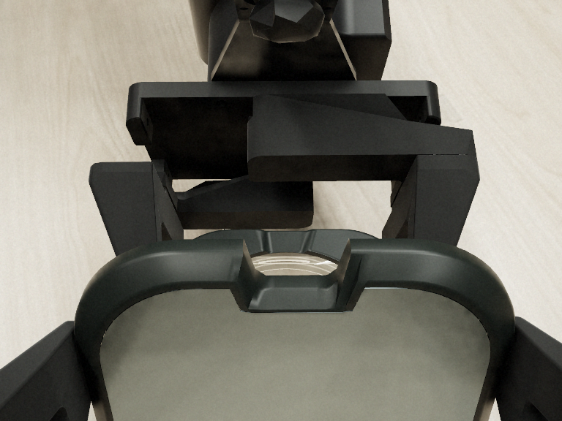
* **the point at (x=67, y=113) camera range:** 0.330m
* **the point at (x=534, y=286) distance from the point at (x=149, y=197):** 0.177m
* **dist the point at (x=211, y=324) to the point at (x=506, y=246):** 0.218m
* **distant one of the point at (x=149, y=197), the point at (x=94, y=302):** The point at (x=149, y=197)
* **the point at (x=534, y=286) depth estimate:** 0.271m
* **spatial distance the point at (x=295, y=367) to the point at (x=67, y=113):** 0.267m
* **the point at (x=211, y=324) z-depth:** 0.097m
